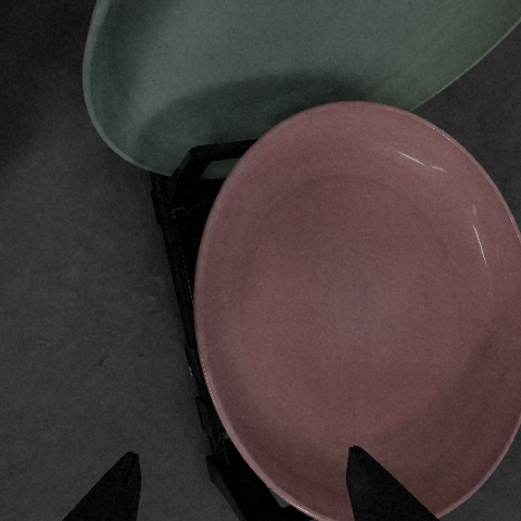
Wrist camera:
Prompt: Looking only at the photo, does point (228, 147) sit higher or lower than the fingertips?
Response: Point (228, 147) is higher in the photo.

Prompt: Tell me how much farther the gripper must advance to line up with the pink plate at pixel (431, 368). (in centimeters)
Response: 12.4 centimeters in the pointing direction.

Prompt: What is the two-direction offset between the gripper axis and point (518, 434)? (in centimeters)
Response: Move 25.7 centimeters to the right and 19.3 centimeters down.

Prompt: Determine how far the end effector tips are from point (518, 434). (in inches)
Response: 15.6 inches.

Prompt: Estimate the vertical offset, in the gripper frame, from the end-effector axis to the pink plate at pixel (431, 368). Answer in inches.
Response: It's 2.2 inches down.

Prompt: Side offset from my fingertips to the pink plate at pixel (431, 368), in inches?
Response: Maybe 4.2 inches to the right.

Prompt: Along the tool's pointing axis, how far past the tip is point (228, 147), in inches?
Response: Around 5.1 inches to go.

